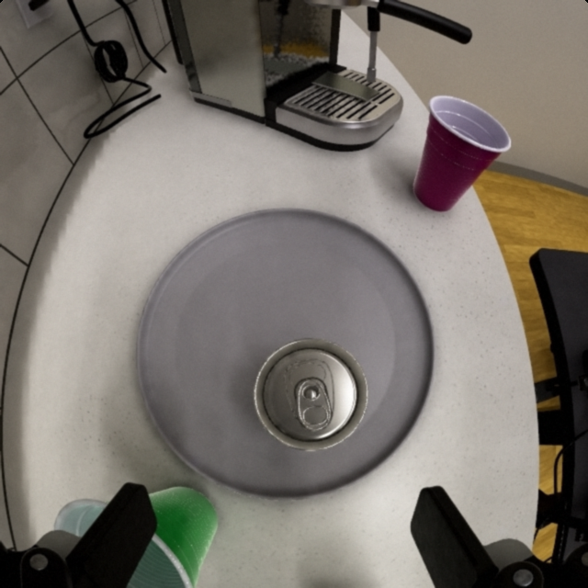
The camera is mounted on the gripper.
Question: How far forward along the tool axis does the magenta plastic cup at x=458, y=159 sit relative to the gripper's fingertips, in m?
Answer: 0.145 meters.

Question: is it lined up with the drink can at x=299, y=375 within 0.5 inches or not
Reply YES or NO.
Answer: NO.

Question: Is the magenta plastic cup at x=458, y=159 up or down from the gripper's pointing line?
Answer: Up.

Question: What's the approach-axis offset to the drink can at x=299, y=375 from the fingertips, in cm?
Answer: 5.2 centimeters.

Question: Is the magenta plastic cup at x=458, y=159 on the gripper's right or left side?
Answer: Right.

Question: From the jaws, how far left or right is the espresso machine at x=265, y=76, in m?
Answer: 0.033 meters left.

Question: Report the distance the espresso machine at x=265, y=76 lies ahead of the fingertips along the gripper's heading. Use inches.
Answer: 9.1 inches.

